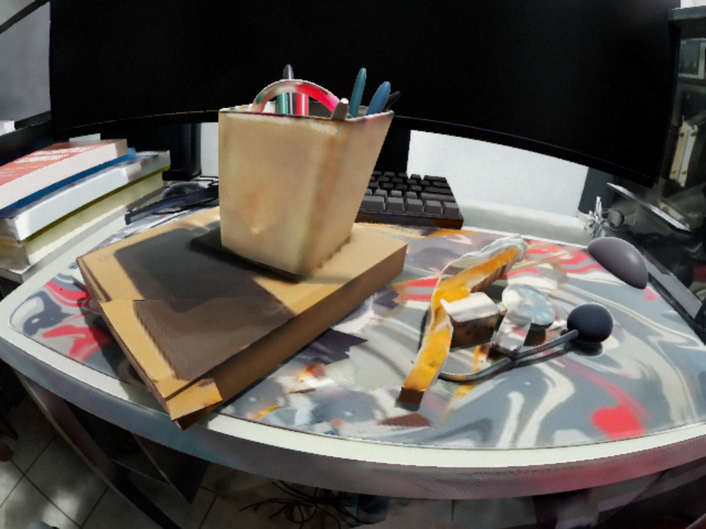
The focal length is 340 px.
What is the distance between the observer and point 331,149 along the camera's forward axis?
178mm

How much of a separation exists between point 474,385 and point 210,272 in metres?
0.184

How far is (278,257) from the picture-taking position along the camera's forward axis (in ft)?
0.729

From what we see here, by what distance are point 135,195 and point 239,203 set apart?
1.087 feet

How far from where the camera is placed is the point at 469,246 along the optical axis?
360 millimetres

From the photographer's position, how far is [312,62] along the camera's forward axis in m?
0.324

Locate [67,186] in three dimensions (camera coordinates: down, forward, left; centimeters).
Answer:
(-9.5, 30.2, 34.9)

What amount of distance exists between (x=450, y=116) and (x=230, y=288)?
298 mm

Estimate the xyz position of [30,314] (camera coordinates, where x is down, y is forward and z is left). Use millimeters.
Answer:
(44, 196, 281)

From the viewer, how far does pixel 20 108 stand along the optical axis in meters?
0.407

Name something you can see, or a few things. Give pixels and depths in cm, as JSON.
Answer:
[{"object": "dark grey mouse", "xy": [619, 263], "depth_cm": 31.3}, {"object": "beige pen holder", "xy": [286, 176], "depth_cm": 19.5}, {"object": "black keyboard", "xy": [425, 196], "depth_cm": 40.2}, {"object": "brown cardboard box", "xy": [232, 310], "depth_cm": 18.2}, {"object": "teal pen", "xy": [356, 94], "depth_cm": 23.6}, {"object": "red book", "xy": [51, 161], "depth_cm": 26.8}]

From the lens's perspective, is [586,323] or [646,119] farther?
[646,119]

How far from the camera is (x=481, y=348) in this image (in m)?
0.215

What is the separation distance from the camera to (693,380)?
0.168 meters

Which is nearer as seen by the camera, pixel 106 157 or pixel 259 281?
pixel 259 281

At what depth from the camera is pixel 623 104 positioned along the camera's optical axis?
290 mm

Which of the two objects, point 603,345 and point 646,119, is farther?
point 646,119

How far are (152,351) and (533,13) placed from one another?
1.523 ft
